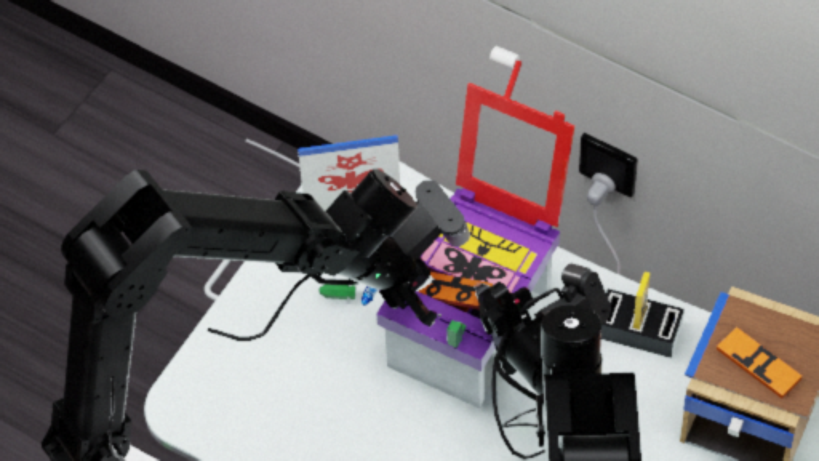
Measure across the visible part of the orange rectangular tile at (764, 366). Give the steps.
Real span ≈ 9.3 cm
Opposite edges: (725, 337), (793, 388)
Apparent span = sqrt((793 - 725)^2 + (388 - 337)^2) = 85 px
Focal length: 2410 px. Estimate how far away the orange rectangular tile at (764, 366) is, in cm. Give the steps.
Distance = focal length * real span / apparent span = 2410 * 9.3 / 85 = 263.7 cm
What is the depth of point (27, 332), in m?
3.600
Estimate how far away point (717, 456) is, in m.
2.697
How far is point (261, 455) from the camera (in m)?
2.714
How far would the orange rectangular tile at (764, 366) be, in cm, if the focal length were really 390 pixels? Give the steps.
Distance = focal length * real span / apparent span = 390 * 9.3 / 85 = 42.7 cm
